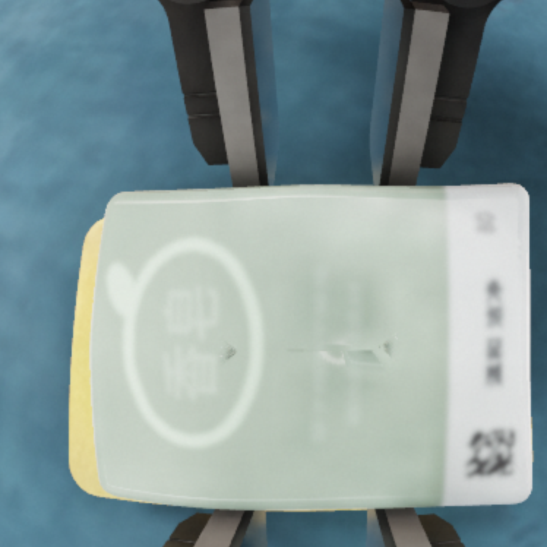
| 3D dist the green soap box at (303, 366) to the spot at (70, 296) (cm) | 10.0 |
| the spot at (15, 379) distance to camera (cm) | 13.3 |
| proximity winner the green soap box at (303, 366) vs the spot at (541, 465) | green soap box at (303, 366) |
